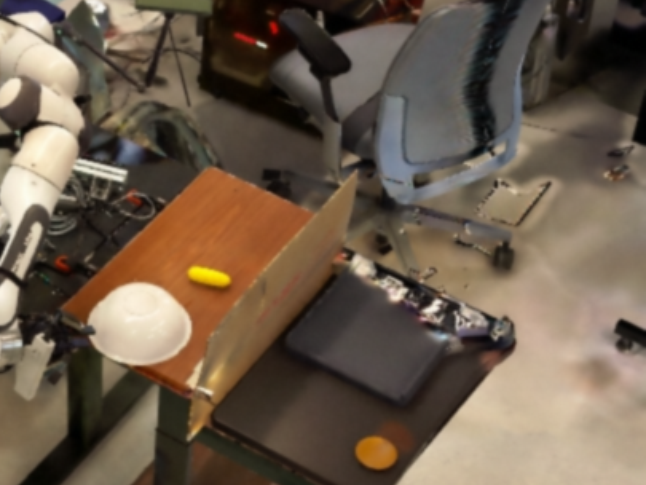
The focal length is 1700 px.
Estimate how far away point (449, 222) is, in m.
4.64
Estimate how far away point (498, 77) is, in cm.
415.6
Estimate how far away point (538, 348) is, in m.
4.48
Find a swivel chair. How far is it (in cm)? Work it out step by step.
Location: (428, 118)
Opposite edges: (271, 80), (519, 126)
Size in the image = √((519 - 271)² + (126 - 80)²) = 252 px
Actual size ≈ 65.0 cm
Depth = focal length × actual size / size in the image = 1700 × 65.0 / 252 = 438.5 cm
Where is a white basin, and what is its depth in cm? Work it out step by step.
Location: (129, 329)
Opposite edges: (107, 295), (170, 358)
Size in the image = √((170 - 107)² + (358 - 295)²) = 89 px
Actual size ≈ 17.9 cm
Depth = focal length × actual size / size in the image = 1700 × 17.9 / 89 = 341.9 cm
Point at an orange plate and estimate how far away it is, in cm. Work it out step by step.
Location: (375, 450)
Opposite edges: (355, 453), (396, 453)
Size in the image = 396 - 355 = 41 px
Actual size ≈ 8.0 cm
Depth = focal length × actual size / size in the image = 1700 × 8.0 / 41 = 331.7 cm
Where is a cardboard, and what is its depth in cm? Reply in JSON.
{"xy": [244, 321], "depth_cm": 334.0}
